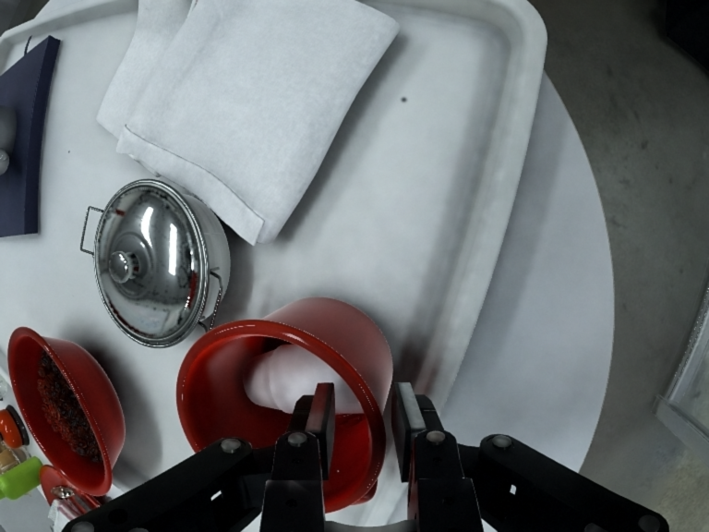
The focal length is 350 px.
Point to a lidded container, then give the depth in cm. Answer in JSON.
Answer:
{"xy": [211, 247], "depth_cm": 18.2}

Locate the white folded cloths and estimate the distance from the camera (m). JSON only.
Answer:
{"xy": [256, 83], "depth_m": 0.168}

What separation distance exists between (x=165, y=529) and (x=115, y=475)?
0.999ft

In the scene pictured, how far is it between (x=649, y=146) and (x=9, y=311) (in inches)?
56.52

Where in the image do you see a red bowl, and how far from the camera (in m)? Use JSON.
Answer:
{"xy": [90, 475], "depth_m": 0.224}

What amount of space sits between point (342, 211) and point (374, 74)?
3.19 inches

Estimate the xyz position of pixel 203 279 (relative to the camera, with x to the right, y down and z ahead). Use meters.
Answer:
(-0.078, 0.007, 0.171)

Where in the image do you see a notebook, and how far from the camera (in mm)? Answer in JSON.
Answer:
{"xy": [26, 92], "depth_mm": 224}

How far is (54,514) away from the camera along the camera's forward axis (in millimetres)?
307

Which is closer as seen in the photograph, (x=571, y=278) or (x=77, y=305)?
(x=571, y=278)

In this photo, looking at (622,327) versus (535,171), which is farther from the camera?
(622,327)

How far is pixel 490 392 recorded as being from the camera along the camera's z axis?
19.3cm

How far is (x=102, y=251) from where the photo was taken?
177 mm

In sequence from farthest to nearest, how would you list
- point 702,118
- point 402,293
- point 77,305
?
point 702,118 → point 77,305 → point 402,293

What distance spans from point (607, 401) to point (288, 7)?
3.970ft

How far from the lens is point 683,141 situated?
0.70m

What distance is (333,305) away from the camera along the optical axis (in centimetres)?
17.8

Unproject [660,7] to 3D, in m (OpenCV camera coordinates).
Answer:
(1.050, -0.886, 0.642)

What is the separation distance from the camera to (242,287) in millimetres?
209

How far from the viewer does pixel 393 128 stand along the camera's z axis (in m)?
0.18

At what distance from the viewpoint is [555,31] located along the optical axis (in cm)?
75.8
